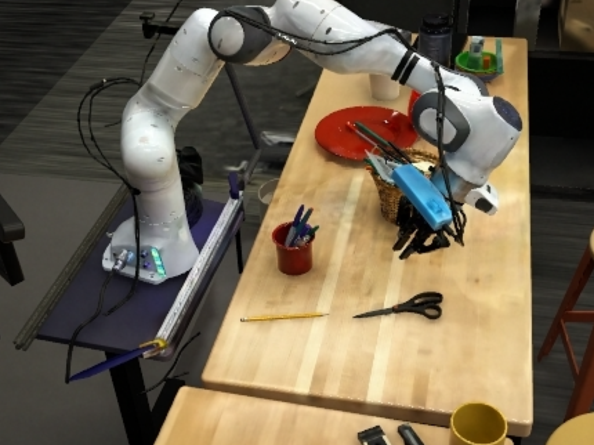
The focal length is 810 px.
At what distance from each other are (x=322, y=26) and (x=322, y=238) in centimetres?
53.9

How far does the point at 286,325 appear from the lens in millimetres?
1592

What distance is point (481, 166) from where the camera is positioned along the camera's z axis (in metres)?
1.371

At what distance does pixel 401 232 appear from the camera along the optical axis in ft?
5.007

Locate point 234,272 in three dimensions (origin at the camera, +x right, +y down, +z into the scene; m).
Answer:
(-0.245, 0.196, 3.144)

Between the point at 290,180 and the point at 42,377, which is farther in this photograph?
the point at 42,377

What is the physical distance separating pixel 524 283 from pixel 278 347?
1.716 ft

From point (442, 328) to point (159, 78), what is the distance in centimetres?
73.5

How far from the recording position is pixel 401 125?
2.129 meters

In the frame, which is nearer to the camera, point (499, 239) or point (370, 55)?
point (370, 55)

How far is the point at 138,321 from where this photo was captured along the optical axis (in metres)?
1.745

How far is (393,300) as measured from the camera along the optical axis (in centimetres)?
163.3

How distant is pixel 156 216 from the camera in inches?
68.86

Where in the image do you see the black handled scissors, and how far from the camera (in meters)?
(405, 306), 1.603 meters

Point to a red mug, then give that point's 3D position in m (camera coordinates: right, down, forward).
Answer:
[286,264], at (-0.022, 0.088, 1.688)

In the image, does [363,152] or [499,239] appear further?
[363,152]

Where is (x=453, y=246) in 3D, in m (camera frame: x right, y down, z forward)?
(0.340, 0.052, 1.757)

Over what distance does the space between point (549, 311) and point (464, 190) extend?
1.661m

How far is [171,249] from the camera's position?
1.805m
